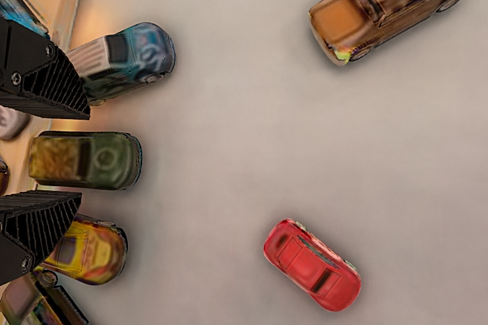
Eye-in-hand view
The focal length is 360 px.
How far would the fingers have to move in a straight line to touch point (16, 306)? 86 millimetres.
